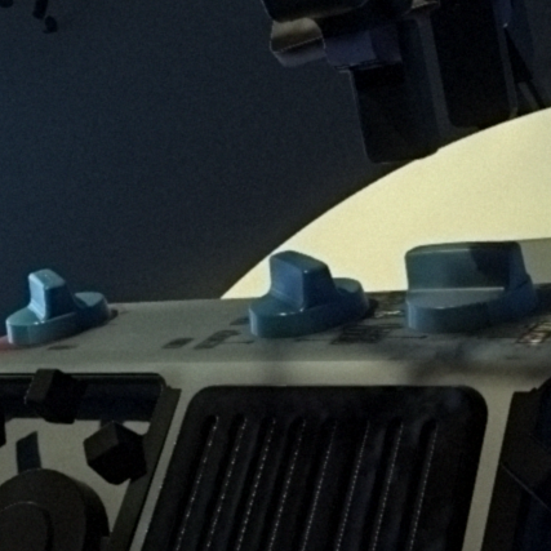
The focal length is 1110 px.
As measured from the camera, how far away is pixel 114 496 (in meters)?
0.383

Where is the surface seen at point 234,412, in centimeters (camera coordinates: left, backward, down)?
(1.3, -33.9, 4.2)

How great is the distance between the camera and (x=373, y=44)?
11.43 inches

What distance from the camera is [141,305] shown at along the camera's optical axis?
0.452 m

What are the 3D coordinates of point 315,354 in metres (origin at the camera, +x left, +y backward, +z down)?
(-0.012, -0.341, 0.024)

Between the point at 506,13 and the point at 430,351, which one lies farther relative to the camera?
the point at 506,13

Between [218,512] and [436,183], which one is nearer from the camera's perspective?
[218,512]

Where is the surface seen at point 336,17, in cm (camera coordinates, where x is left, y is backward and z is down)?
(-1.6, -29.1, -6.7)

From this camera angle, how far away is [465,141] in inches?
34.18

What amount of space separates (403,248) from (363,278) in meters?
0.038

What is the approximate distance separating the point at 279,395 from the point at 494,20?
13.1cm

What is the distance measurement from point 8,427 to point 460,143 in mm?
529

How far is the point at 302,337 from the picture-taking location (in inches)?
14.05

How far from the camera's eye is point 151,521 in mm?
334

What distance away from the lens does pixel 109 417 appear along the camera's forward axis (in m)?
0.405

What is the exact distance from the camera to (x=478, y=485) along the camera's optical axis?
0.286 metres

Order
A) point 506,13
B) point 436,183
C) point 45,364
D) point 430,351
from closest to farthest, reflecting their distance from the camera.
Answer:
point 430,351 < point 506,13 < point 45,364 < point 436,183

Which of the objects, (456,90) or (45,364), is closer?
(456,90)

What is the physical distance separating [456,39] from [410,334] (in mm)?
94

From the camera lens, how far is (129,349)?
39.1 cm

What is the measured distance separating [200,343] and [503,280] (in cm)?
10.8

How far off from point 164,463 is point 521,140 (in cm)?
56.0

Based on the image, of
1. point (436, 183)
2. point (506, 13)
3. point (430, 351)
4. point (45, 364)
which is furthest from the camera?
point (436, 183)
